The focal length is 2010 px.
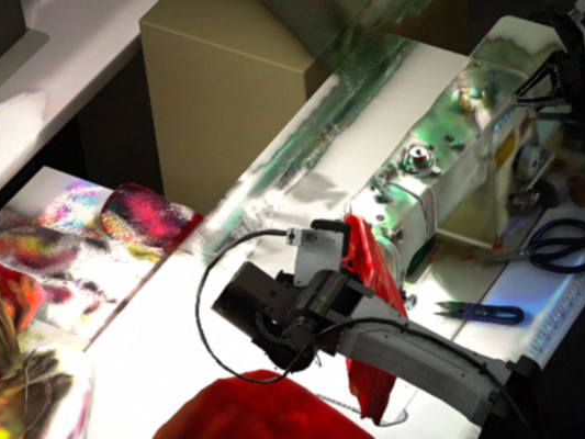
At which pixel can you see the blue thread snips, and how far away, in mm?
(486, 308), 2874 mm

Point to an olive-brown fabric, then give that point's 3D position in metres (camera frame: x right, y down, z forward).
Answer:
(7, 369), at (-0.402, 0.211, 2.842)

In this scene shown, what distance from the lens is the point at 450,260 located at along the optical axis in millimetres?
2967

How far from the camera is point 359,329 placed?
2.145 m

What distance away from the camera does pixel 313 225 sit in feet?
7.496

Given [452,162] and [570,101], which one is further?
[452,162]

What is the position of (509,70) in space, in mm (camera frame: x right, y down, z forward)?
(314, -215, 2909)

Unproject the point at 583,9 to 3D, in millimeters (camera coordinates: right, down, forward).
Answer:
(358, -259, 2476)

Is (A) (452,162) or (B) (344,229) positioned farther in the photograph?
(A) (452,162)

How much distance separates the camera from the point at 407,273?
2944mm

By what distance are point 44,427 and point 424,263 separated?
615mm

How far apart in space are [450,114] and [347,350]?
29.76 inches

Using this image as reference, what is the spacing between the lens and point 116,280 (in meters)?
3.019

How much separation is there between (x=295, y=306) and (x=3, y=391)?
74.6 centimetres

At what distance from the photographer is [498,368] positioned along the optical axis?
7.032ft

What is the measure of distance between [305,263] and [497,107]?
26.59 inches

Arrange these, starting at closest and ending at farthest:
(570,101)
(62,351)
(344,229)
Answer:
(344,229) → (570,101) → (62,351)

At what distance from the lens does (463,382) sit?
2127 mm

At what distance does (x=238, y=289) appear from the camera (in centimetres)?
220.6

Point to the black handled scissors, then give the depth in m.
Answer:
(515, 255), 2.954 m
